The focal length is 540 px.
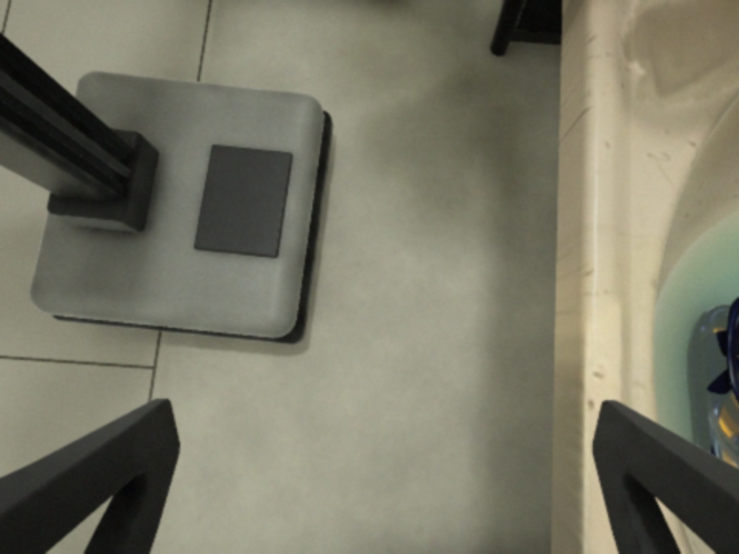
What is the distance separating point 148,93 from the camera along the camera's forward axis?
40.96 inches

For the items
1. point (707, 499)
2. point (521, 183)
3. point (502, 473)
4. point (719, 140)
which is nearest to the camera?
point (707, 499)

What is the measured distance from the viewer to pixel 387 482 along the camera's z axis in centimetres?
109.0

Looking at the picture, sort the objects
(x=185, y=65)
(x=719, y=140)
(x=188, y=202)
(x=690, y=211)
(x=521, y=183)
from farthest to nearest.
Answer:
(x=185, y=65) → (x=521, y=183) → (x=188, y=202) → (x=690, y=211) → (x=719, y=140)

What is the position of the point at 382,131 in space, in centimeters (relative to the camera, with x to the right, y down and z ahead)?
(3.2, -33.1, 122.5)

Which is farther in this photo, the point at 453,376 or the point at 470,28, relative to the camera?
the point at 470,28

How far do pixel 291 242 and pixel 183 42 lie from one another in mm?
637

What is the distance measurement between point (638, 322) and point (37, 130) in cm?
72.7

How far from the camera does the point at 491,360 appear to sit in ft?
3.685

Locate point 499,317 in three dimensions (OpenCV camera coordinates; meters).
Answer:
(0.281, 0.087, 1.139)

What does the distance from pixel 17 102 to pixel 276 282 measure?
0.445 metres

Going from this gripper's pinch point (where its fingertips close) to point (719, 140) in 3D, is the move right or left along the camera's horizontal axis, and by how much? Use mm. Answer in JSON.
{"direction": "right", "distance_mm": 214}

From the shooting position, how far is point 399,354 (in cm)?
113.4

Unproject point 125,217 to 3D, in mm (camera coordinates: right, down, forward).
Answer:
(-401, -98, 921)

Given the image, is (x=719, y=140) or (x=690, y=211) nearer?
(x=719, y=140)

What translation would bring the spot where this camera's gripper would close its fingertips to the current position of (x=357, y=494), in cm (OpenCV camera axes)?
(-2.6, 40.8, 97.4)

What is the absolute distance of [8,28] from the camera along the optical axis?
130.6cm

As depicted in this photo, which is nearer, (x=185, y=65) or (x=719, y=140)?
(x=719, y=140)

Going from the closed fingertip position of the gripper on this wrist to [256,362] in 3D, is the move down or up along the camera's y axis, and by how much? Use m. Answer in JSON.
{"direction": "down", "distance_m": 0.147}

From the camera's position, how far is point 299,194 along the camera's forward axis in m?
1.000

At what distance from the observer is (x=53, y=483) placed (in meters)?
0.077

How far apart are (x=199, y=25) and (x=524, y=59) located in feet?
2.510

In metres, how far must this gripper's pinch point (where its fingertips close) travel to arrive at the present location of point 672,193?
0.197

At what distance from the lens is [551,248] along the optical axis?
1160 millimetres

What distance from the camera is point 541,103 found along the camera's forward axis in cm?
122.2

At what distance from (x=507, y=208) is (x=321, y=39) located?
23.22 inches

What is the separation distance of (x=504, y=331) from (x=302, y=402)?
44.9 cm
